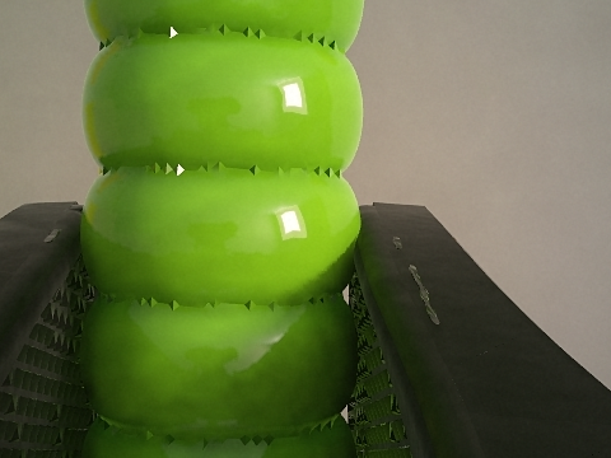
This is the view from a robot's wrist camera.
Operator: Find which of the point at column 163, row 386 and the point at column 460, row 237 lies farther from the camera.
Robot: That would be the point at column 460, row 237.
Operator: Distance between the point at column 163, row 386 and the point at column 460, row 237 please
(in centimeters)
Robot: It comes to 12.8 centimetres.
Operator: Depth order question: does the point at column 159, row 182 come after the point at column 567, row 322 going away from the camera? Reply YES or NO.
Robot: NO
